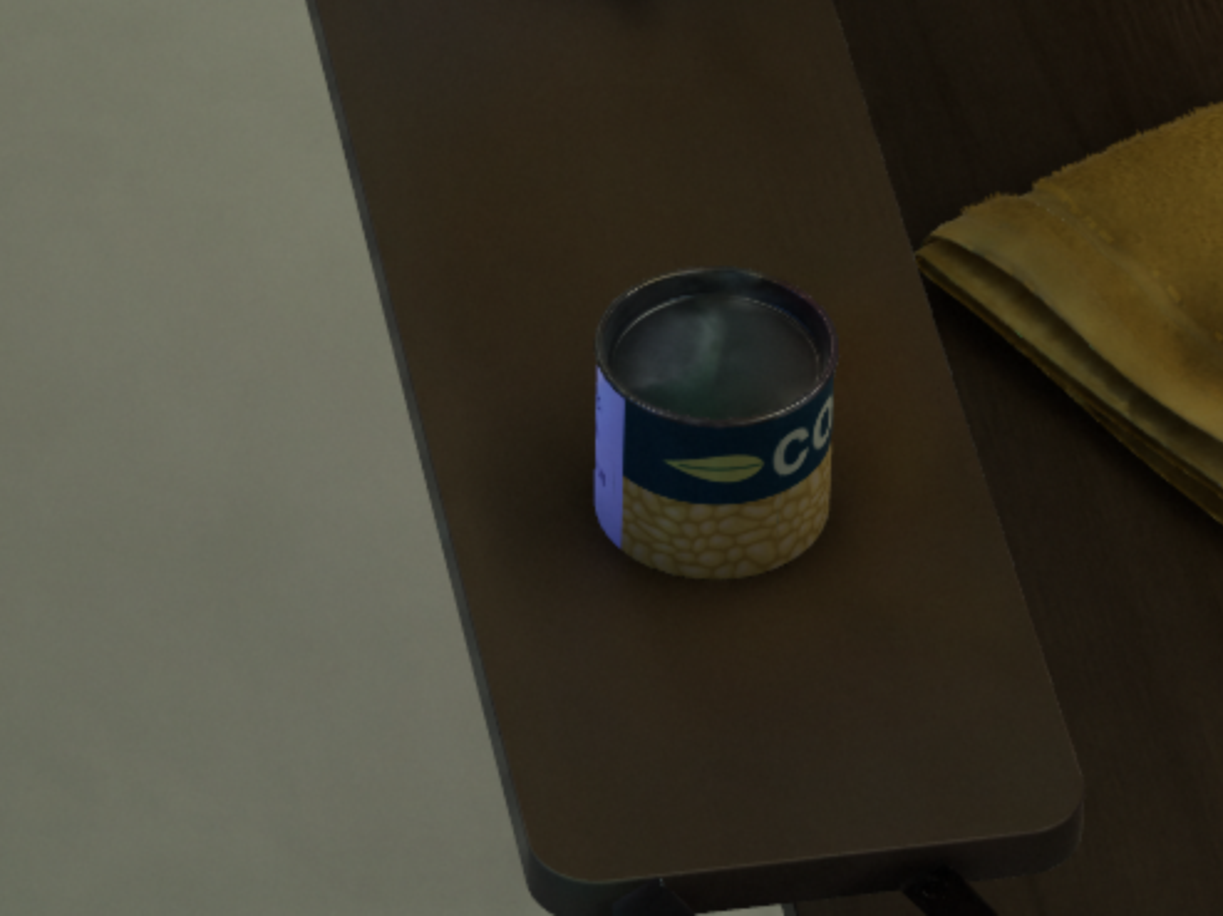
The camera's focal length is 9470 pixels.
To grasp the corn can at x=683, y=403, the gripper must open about 0.06 meters.
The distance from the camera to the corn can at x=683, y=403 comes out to 2.50 meters.
